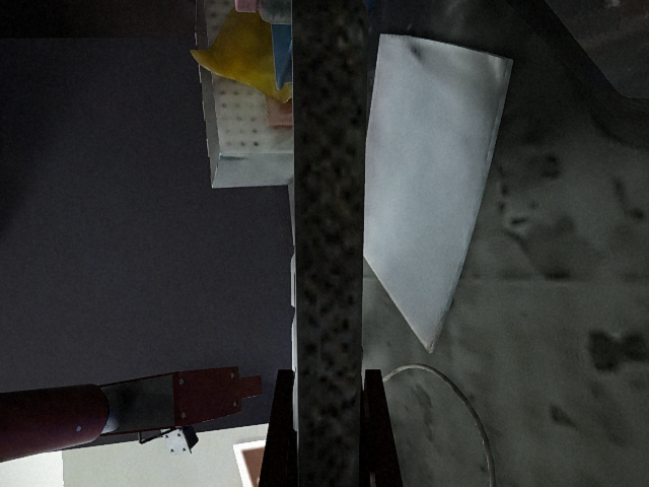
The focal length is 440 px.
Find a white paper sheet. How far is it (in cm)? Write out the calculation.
Position in the image: (420, 149)
Edge pixels: (393, 301), (447, 42)
Span in pixels = √((447 − 393)² + (301 − 42)²) = 265 px
Actual span ≈ 19.4 cm
Depth = focal length × actual span / span in pixels = 440 × 19.4 / 265 = 32.2 cm
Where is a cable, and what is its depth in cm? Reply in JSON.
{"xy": [435, 371], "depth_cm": 29.8}
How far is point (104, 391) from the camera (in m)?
0.375
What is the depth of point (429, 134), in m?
0.280
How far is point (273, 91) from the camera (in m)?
0.554
